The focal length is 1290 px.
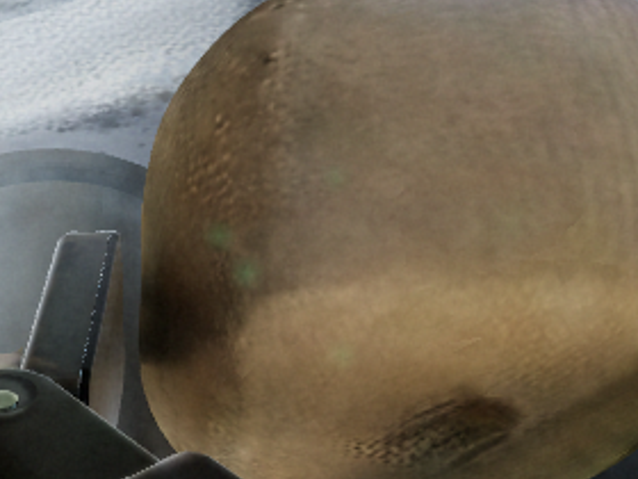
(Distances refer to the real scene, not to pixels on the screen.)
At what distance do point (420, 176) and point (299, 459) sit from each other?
39 millimetres

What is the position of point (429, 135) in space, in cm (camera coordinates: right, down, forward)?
(1.2, -1.1, 13.9)

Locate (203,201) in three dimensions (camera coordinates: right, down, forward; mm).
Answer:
(-13, -4, 146)

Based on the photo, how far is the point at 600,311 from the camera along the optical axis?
141 millimetres

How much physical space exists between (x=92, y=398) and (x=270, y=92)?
42 millimetres

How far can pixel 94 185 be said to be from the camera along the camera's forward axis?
19.4 cm

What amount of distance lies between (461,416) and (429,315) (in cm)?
2.0

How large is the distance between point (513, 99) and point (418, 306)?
2.5 cm

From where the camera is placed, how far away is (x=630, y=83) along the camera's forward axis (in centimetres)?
14.8

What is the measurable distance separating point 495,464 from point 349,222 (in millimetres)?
42

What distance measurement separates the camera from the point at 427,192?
0.447 feet

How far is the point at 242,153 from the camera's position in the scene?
144 millimetres

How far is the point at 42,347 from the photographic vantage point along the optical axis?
0.417 feet

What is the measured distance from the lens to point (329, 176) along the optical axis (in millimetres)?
138

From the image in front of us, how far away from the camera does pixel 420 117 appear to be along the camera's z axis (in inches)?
5.53

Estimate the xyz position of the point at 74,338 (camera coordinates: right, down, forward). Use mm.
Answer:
(-25, 10, 129)

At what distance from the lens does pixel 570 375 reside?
147 millimetres
